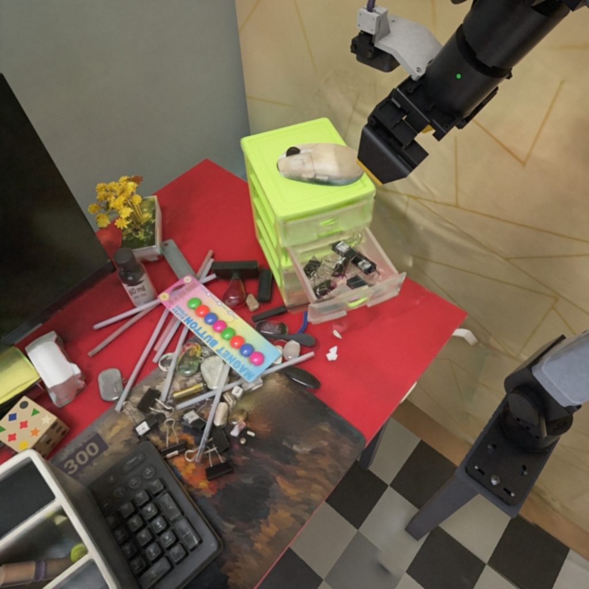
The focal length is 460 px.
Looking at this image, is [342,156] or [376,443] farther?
[376,443]

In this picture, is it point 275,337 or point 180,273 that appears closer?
point 275,337

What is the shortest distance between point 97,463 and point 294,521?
0.872 ft

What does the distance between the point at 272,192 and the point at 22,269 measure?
31.9cm

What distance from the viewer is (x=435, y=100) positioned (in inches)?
15.90

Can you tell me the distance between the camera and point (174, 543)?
0.519 m

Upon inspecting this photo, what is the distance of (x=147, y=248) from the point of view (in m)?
0.759

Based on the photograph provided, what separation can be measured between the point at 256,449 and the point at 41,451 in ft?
0.894

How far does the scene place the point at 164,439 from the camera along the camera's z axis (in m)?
0.613

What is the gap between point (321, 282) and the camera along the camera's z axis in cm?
62.1

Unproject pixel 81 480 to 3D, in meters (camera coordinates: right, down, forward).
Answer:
(-0.271, 0.236, 0.585)

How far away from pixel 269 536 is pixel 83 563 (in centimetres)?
20.7

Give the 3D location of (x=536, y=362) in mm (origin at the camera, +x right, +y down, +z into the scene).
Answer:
(260, 73, 493)

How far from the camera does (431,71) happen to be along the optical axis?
0.397 meters

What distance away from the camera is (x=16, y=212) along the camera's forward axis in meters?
0.519

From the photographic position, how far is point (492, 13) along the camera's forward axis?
33.2 cm

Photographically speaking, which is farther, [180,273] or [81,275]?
[180,273]
